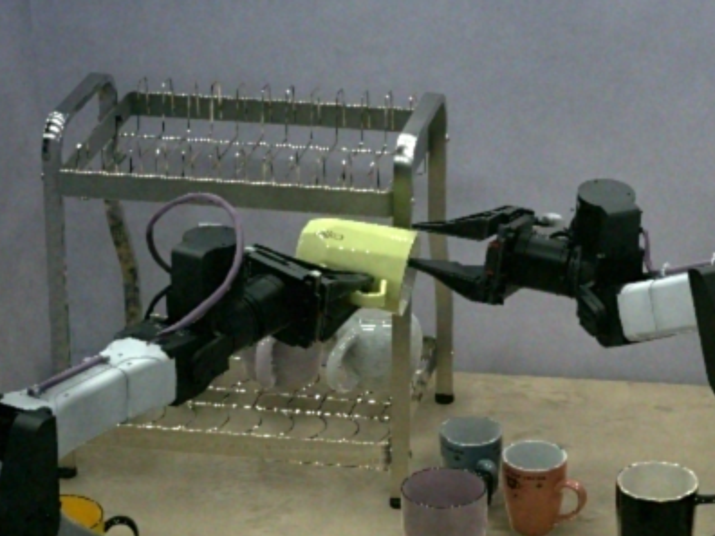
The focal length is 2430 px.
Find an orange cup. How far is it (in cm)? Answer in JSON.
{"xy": [537, 461], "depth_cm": 263.2}
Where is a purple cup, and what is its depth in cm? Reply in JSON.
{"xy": [432, 518], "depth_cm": 250.3}
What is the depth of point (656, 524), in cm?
246.9
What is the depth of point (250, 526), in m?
2.639
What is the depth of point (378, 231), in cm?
240.2
